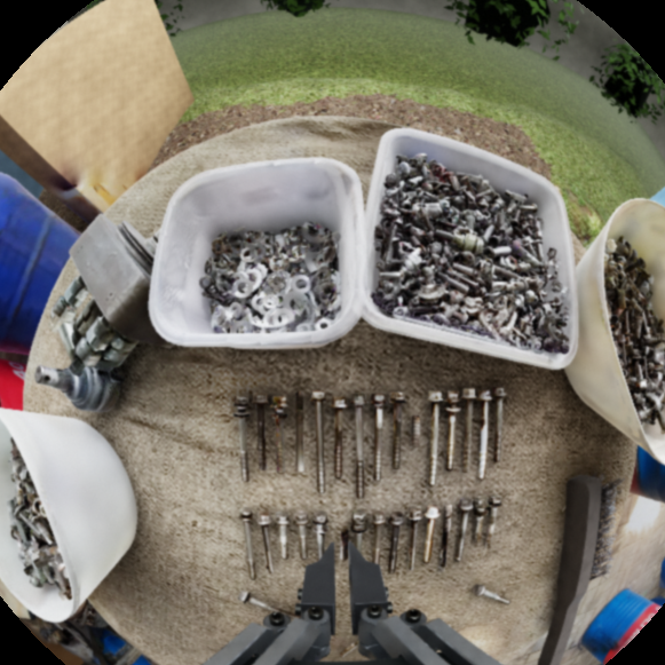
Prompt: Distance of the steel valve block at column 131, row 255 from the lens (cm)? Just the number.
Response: 12

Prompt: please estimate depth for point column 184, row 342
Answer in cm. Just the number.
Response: 11

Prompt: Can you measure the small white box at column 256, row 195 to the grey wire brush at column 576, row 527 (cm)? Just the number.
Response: 32

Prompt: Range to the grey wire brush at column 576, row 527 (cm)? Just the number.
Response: 13

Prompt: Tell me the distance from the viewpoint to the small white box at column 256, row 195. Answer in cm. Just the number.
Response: 15

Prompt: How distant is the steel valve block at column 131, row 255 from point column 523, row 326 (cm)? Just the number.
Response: 23

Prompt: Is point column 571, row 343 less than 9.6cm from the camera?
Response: no

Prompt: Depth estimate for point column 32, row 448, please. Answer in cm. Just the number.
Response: 8

